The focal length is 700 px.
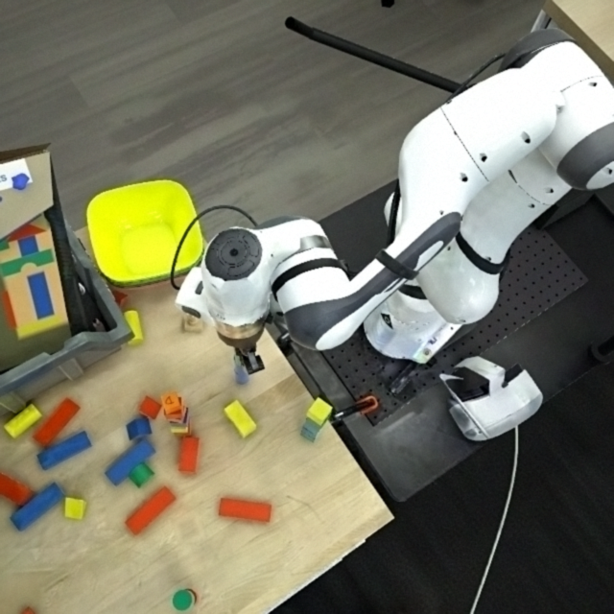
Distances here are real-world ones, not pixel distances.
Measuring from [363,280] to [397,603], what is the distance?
147.5cm

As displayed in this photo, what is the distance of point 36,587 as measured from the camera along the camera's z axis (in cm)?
115.9

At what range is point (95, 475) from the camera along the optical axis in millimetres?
1237

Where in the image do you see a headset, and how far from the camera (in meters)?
(488, 420), 1.356 meters

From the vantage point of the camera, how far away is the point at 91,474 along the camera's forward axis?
123.7 cm

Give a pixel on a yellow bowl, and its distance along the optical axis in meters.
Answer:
(129,227), 1.384 meters

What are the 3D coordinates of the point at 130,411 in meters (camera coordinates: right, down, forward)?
(-0.325, 0.192, 1.287)

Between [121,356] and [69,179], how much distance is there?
1.36 m

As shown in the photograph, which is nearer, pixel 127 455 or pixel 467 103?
pixel 467 103

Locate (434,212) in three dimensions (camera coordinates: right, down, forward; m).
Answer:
(0.149, -0.111, 0.819)

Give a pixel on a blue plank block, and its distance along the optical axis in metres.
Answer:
(141, 452), 1.244 metres

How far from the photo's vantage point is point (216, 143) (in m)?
2.59

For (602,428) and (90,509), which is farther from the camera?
(602,428)

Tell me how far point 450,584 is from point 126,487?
120.5 centimetres

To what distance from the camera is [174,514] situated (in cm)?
122.2

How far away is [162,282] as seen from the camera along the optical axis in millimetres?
1308

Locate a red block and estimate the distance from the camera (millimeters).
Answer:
[234, 510], 1218 millimeters

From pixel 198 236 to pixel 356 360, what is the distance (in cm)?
41.8

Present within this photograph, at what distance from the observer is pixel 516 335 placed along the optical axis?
1.52 metres

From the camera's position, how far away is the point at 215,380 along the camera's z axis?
4.340 ft

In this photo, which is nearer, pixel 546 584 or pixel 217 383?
pixel 217 383
